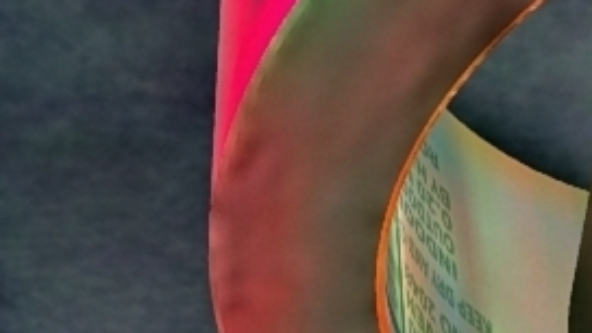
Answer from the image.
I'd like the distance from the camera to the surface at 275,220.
0.114 meters
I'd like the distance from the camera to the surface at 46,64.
0.162 meters
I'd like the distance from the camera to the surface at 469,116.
0.167 meters
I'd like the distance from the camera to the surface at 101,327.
0.189 meters
